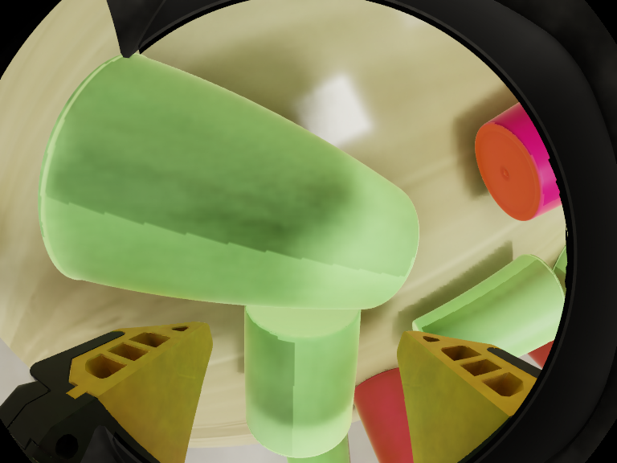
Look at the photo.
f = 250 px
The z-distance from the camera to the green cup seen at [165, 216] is 34 millimetres.
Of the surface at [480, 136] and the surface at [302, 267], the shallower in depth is the surface at [302, 267].
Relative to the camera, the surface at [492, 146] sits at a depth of 75 millimetres.
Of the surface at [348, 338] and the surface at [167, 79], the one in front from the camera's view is the surface at [167, 79].
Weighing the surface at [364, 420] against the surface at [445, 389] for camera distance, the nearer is the surface at [445, 389].
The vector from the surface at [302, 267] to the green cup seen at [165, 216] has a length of 27 millimetres.
